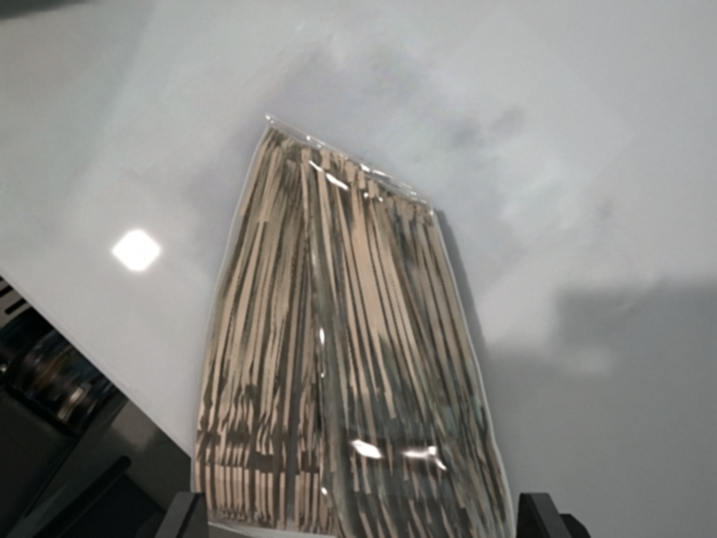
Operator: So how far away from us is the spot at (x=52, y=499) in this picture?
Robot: Maybe 605 mm.
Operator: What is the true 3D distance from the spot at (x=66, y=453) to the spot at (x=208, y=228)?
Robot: It's about 357 mm.
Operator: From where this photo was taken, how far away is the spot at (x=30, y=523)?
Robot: Roughly 586 mm.
